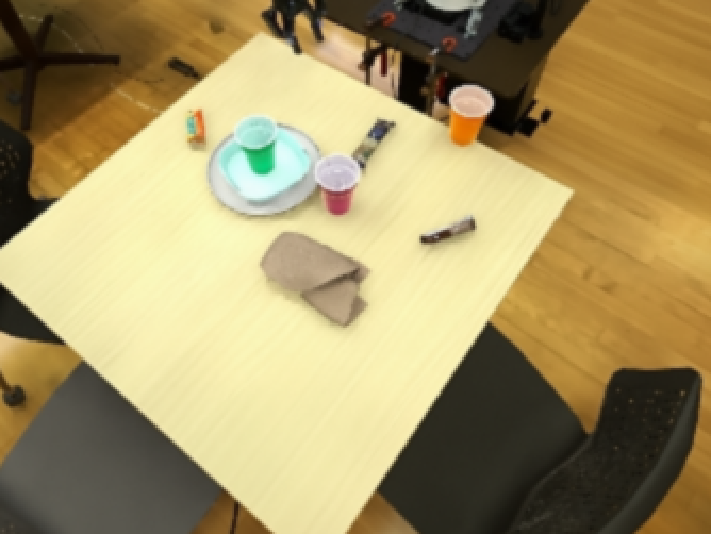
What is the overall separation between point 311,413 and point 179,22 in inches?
87.85

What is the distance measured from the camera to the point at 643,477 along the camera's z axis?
906 millimetres

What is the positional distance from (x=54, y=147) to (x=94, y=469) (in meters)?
1.467

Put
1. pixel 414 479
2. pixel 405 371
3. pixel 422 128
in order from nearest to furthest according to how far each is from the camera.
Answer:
pixel 405 371 → pixel 414 479 → pixel 422 128

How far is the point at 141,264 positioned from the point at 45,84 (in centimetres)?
171.3

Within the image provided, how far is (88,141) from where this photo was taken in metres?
2.252

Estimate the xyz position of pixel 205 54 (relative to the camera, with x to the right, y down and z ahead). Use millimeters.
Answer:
(-673, -951, 2511)

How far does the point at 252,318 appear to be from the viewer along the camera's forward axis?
3.741ft

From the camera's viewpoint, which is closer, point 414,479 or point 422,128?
point 414,479

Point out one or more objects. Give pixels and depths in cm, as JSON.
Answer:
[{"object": "brown cloth", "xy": [301, 269], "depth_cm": 114.7}, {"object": "gray chair", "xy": [79, 460], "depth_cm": 129.1}, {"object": "gray round plate", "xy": [294, 201], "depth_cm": 126.8}, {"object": "orange cup", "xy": [471, 111], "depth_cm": 133.4}]

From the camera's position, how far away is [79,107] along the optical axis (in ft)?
7.688

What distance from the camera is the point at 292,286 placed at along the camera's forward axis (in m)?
1.139

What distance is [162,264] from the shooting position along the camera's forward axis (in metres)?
1.193

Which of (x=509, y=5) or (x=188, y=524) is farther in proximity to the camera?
(x=509, y=5)

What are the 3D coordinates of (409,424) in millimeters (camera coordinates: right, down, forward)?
(91, 273, 1052)

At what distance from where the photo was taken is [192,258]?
1.201 metres

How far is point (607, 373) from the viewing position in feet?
6.031

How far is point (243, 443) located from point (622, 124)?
6.535 ft
